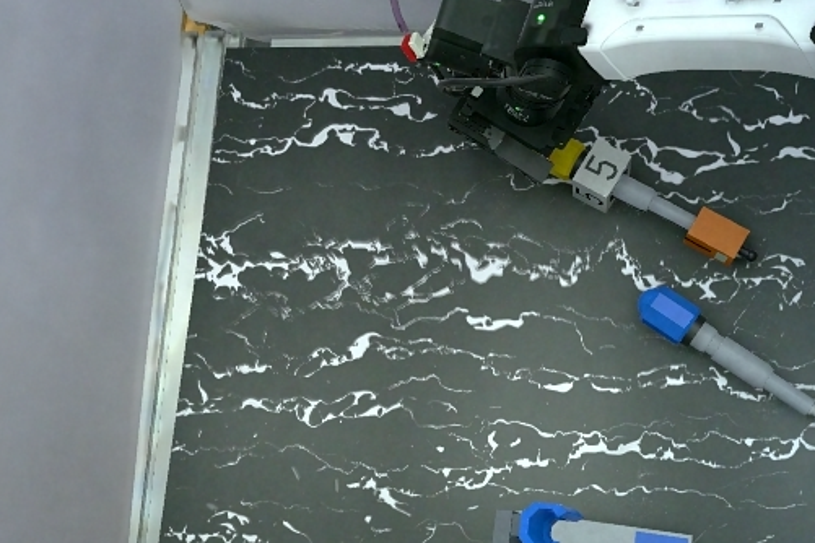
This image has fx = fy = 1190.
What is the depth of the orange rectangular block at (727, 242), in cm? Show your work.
Physical span ≈ 6.3 cm
Edge pixels: (693, 224), (756, 258)
Apparent span = √((756 − 693)² + (258 − 224)²) = 72 px
Depth = focal length × physical span ÷ apparent span = 1190 × 6.3 ÷ 72 = 104.1 cm
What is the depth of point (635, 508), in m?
1.03
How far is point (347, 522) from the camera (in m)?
1.08
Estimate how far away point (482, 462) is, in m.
1.07
